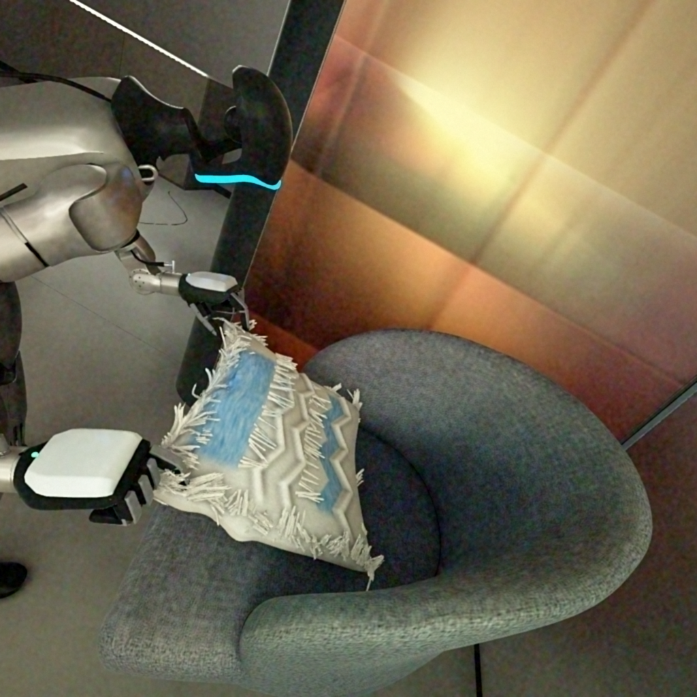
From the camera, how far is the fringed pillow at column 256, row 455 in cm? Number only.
58.0
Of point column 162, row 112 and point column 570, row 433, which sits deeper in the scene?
point column 570, row 433
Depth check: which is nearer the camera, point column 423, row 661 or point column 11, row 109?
point column 11, row 109
